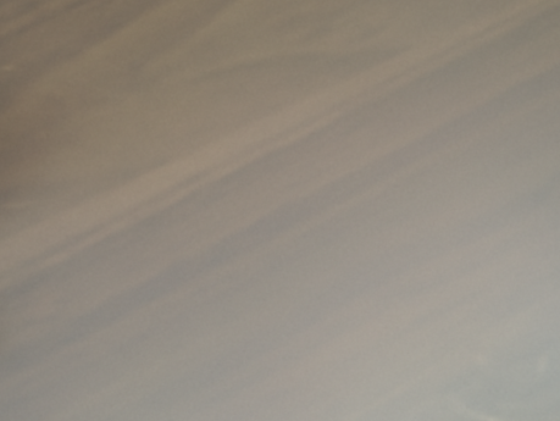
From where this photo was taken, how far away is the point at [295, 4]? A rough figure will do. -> 0.60 m
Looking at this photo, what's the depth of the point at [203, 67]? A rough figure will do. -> 0.59 m
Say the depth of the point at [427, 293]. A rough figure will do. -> 0.56 m
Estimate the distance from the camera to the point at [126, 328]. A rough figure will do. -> 0.56 m
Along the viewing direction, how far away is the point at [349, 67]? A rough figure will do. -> 0.59 m
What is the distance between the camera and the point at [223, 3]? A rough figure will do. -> 0.60 m
